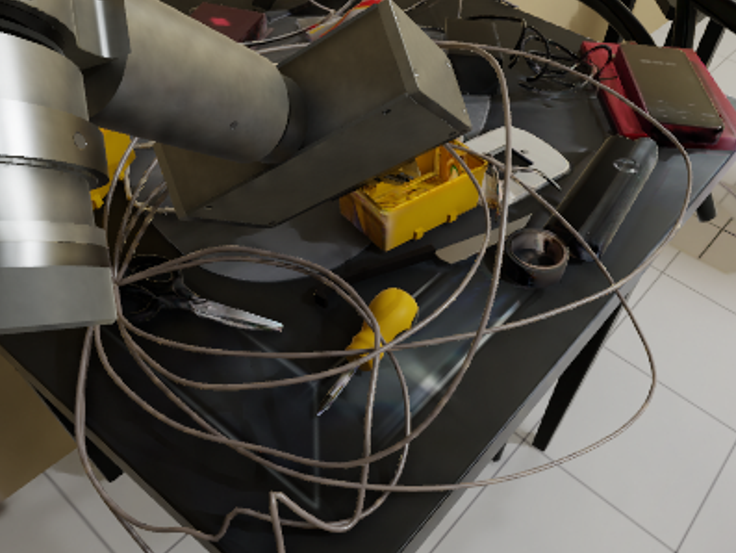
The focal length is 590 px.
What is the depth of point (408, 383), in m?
0.385
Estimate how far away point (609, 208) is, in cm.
47.6
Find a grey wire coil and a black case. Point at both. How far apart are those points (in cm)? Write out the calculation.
Grey wire coil: at (219, 437), depth ≈ 31.6 cm
Black case: at (603, 212), depth ≈ 47.2 cm
Difference in the image plane ≈ 29.8 cm
Depth difference = 47.2 − 31.6 = 15.6 cm
Distance = √(difference in the image plane² + depth difference²) = √(29.8² + 15.6²) = 33.6 cm
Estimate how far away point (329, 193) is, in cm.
36.4
